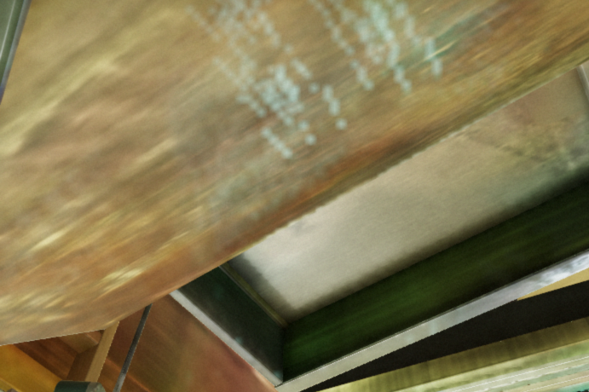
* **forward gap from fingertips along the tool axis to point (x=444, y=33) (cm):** 16.8
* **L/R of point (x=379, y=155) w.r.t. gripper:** right
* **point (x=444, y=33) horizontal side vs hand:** right
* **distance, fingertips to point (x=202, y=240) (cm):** 27.8
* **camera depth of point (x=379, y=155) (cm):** 37.0
